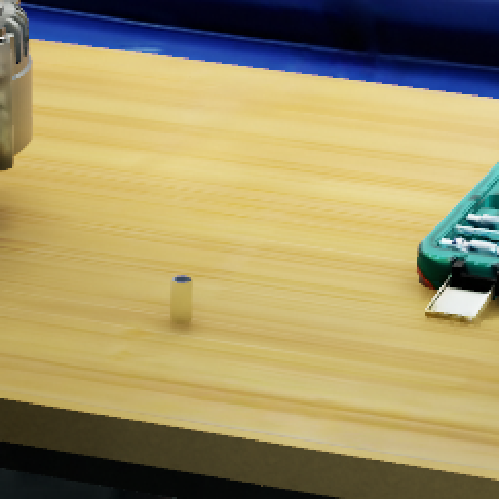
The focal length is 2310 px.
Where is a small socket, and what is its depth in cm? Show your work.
Pixel: (179, 317)
Endpoints: (181, 275), (181, 324)
Span in pixels = 324 - 275 = 49 px
Actual span: about 2.8 cm
Depth = focal length * actual span / span in pixels = 2310 * 2.8 / 49 = 132.0 cm
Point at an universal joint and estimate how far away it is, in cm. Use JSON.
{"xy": [495, 251], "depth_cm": 138.0}
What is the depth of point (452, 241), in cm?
138.6
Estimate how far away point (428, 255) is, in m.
1.370
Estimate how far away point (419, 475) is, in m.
1.161
